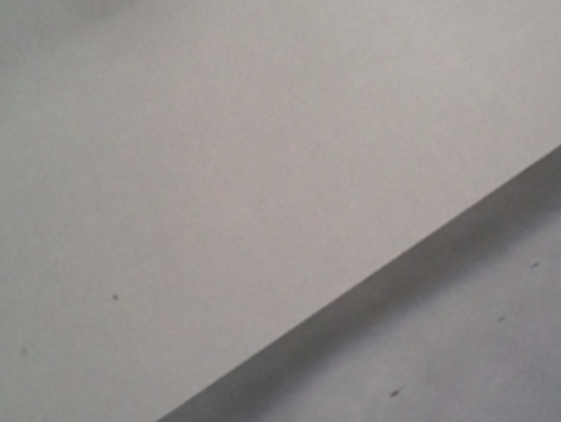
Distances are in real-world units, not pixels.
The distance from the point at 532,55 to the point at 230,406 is 44.7 cm.
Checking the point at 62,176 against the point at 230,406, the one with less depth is the point at 62,176.
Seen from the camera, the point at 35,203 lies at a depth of 81.8 cm.
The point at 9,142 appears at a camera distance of 81.4 cm.
